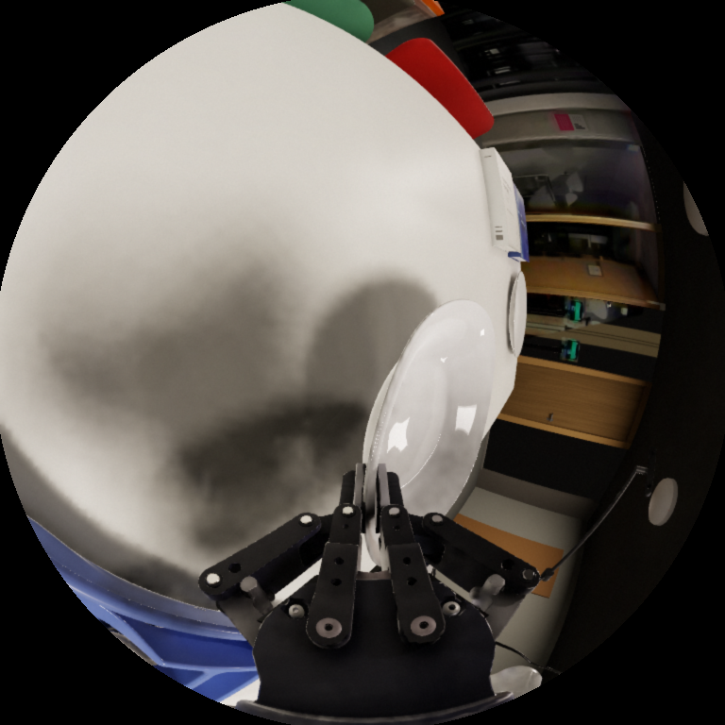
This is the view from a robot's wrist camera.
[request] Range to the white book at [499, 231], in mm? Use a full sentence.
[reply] Relative to the camera, the white book at [499, 231] sits at a depth of 437 mm.
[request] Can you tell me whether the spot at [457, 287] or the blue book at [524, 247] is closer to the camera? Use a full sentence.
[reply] Measured from the camera, the closer of the spot at [457, 287] and the blue book at [524, 247] is the spot at [457, 287].
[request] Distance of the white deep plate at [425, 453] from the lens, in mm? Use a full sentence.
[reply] Seen from the camera, the white deep plate at [425, 453] lies at a depth of 233 mm.
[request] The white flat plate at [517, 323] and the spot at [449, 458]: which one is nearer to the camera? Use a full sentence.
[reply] Comparing the white flat plate at [517, 323] and the spot at [449, 458], the smaller distance from the camera belongs to the spot at [449, 458].
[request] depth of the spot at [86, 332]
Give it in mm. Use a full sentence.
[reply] The z-distance from the camera to the spot at [86, 332] is 70 mm.
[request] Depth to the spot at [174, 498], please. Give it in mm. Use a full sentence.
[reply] In camera coordinates, the spot at [174, 498] has a depth of 112 mm.
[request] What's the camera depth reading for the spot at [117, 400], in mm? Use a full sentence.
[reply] The spot at [117, 400] has a depth from the camera of 87 mm.
